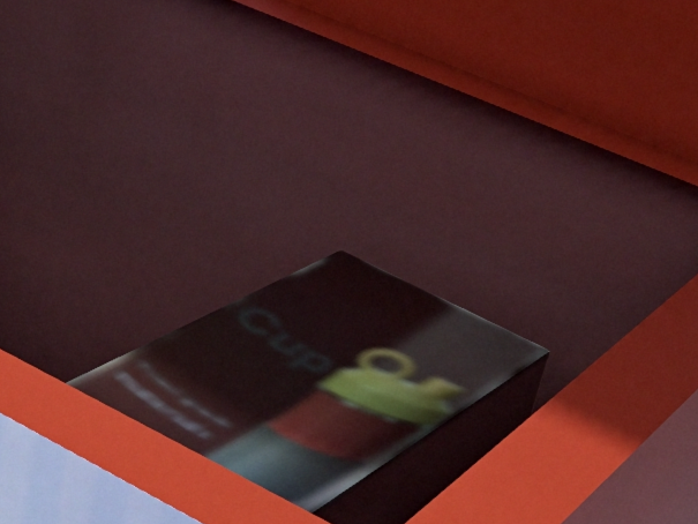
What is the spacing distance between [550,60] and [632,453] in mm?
124

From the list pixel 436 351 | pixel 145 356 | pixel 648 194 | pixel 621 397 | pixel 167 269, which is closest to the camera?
pixel 621 397

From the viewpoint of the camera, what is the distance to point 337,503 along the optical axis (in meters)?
0.257

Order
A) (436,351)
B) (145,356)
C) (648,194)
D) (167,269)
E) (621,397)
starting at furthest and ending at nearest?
(167,269), (648,194), (436,351), (145,356), (621,397)

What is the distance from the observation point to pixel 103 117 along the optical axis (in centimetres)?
39.2

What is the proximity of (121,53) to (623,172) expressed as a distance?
11.6 centimetres

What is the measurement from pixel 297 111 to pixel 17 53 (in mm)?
74

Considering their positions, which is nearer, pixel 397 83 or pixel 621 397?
pixel 621 397

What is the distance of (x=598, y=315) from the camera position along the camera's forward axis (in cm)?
34.4

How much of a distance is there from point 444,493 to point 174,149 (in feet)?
0.618

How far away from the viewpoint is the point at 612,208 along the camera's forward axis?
1.102ft

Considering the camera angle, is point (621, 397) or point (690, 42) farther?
point (690, 42)

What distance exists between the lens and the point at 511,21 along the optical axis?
0.337 meters

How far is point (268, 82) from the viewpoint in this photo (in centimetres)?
36.7

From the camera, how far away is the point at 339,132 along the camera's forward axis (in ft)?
1.187

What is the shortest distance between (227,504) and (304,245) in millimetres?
178

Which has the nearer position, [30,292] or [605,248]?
[605,248]

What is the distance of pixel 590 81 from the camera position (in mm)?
332

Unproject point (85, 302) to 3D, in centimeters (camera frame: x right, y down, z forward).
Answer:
(-6.1, 0.9, 41.1)

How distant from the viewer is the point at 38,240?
41.3 cm

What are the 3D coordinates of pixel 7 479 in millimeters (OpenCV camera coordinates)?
(-40, 26, 208)

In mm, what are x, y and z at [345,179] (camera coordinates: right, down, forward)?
(-1, -17, 365)

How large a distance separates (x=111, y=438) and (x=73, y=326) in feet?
0.697
